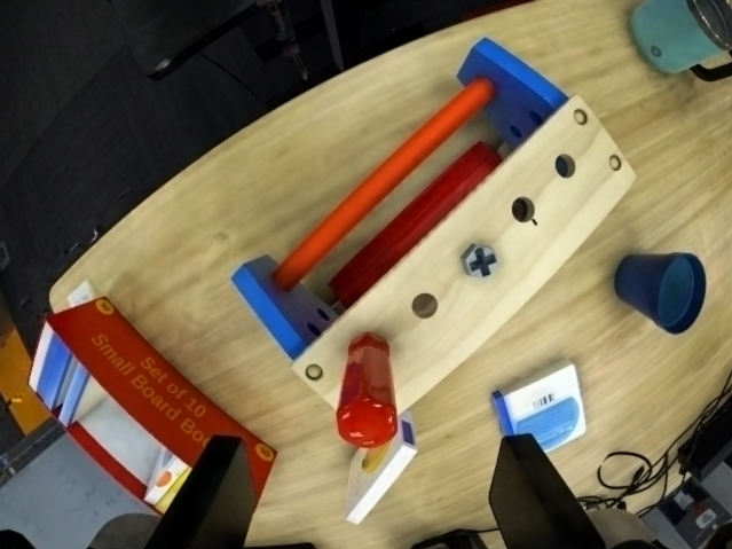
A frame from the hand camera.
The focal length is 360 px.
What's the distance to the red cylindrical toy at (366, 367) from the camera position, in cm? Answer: In this image, the depth of the red cylindrical toy at (366, 367) is roughly 15.2 centimeters.
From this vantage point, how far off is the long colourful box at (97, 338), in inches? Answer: From the viewpoint of this photo, the long colourful box at (97, 338) is 10.8 inches away.
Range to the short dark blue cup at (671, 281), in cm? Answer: The estimated depth of the short dark blue cup at (671, 281) from the camera is 27.5 centimeters.
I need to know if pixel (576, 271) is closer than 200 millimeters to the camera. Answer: no
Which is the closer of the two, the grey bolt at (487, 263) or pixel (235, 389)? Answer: Between the grey bolt at (487, 263) and pixel (235, 389), the one closer to the camera is the grey bolt at (487, 263).
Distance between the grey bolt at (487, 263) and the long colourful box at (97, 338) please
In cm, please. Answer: The estimated distance from the long colourful box at (97, 338) to the grey bolt at (487, 263) is 34.5 centimeters.
